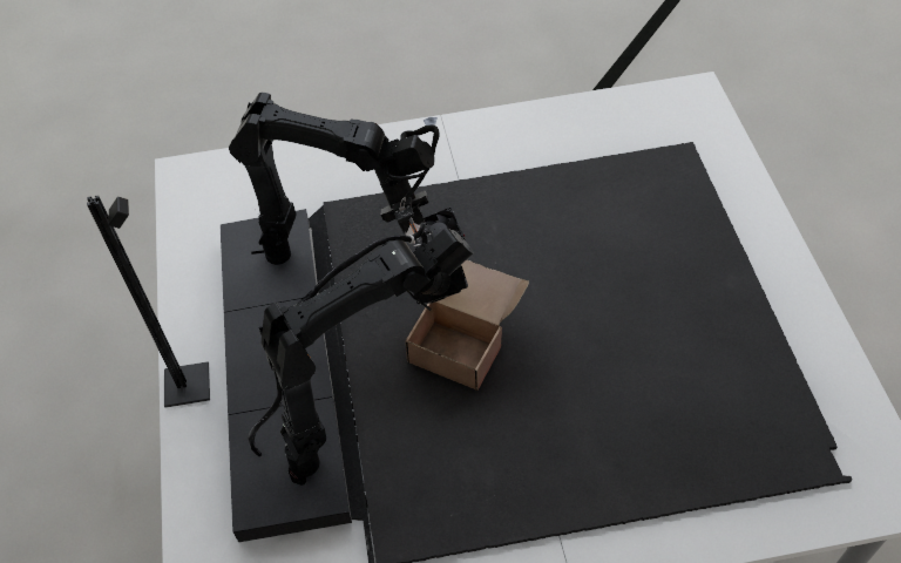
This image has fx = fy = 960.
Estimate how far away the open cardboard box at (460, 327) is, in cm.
215.6
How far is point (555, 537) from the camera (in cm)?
191.7
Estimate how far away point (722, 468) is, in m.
1.98
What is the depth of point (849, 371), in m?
2.13
